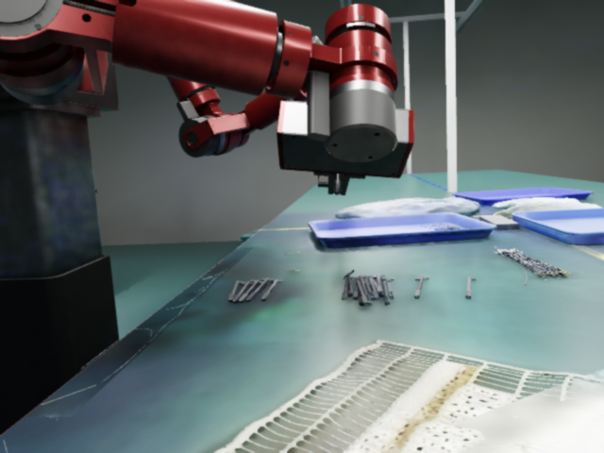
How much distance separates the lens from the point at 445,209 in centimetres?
125.0

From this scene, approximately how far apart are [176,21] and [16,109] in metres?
0.407

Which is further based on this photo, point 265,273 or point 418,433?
point 265,273

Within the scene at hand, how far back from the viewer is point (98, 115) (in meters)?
0.798

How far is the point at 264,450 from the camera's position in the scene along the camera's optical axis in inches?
12.03

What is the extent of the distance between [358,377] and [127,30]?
0.989 feet

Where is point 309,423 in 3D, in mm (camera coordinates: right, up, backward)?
(5, -128, -334)

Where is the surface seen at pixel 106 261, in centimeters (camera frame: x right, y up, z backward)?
(-31.0, -5.6, -81.2)

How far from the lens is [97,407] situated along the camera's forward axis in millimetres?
372

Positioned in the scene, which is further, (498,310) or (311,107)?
(498,310)

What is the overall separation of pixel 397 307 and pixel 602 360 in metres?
0.211

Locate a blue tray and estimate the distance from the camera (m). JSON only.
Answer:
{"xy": [379, 226], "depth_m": 1.156}

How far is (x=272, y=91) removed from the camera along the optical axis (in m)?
0.401

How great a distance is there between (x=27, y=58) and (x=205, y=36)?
0.131 m

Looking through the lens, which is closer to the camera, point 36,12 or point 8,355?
point 36,12

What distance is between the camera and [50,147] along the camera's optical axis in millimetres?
691

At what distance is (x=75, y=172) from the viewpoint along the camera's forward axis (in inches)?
29.59

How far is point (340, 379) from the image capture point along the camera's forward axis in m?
0.392
